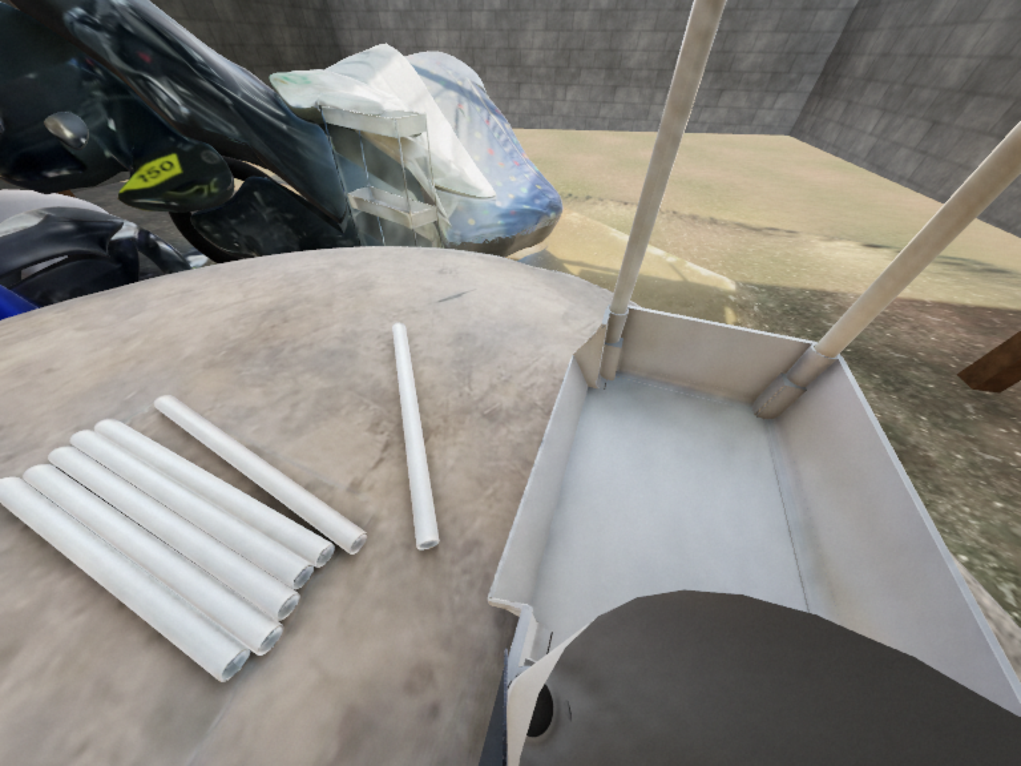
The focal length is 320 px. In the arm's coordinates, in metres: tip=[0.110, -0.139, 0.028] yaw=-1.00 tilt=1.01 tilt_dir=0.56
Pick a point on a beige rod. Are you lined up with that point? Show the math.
Beige rod: at (977, 184)
Spot straight below the gripper: (523, 660)
Offset right in the image ≈ 0.223 m
Offset up in the image ≈ 0.172 m
Image right, in the arm's axes = (cos(yaw), sin(yaw)) = (cos(-1.00), sin(-1.00)) = (0.540, -0.841)
Image up, in the arm's axes = (-sin(yaw), cos(yaw)) = (0.841, 0.540)
Move = offset right × image right + offset up × image up = 0.223 × (0.540, -0.841) + 0.172 × (0.841, 0.540) = (0.265, -0.095) m
Goal = tip + move = (0.110, -0.139) + (0.265, -0.095) = (0.375, -0.234) m
Length of the move = √(0.265² + (-0.095)²) = 0.282 m
Lined up (within 0.02 m)? 0.282 ≥ 0.02, so no
